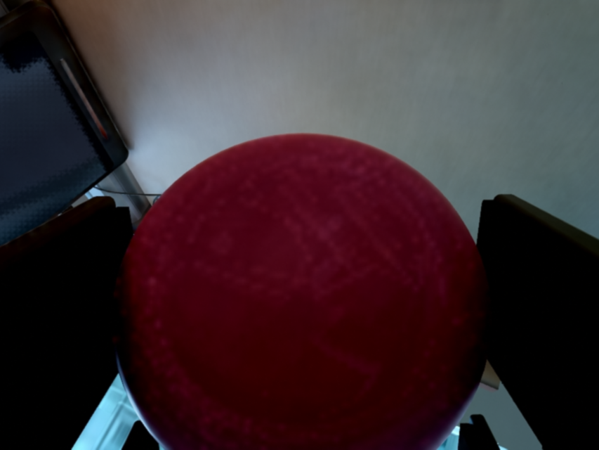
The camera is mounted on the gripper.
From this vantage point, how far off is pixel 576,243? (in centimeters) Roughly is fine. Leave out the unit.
6
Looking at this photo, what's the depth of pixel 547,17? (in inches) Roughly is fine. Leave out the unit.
13
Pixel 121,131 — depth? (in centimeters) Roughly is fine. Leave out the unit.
75
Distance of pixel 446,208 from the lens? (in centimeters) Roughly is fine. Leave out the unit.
7
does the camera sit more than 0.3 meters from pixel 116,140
yes
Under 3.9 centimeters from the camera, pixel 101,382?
no
